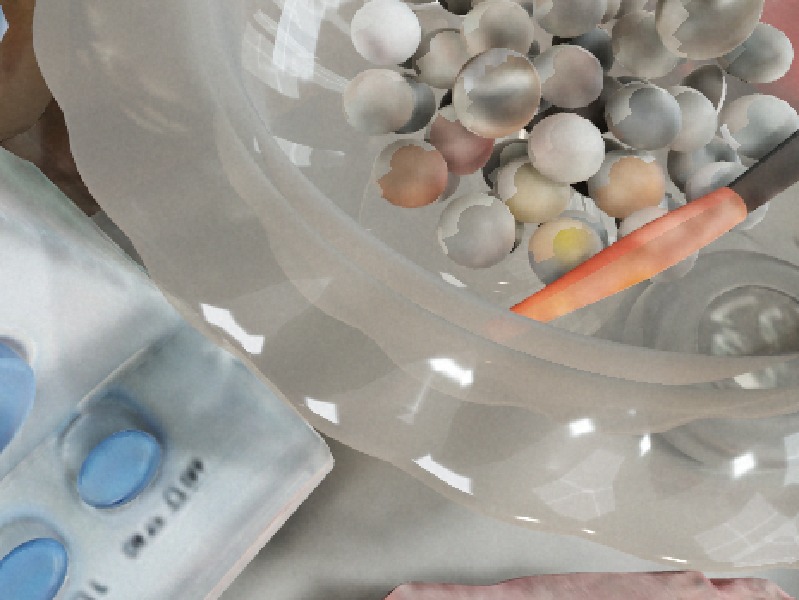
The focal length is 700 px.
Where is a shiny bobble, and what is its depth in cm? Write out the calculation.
Location: (483, 81)
Endpoints: (451, 92), (540, 92)
Span in the image = 540 - 451 = 89 px
Physical span ≈ 1.7 cm
Distance = focal length * physical span / span in the image = 700 * 1.7 / 89 = 13.4 cm
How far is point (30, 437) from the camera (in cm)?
16.7
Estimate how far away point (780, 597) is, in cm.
15.5
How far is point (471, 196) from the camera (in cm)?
15.4
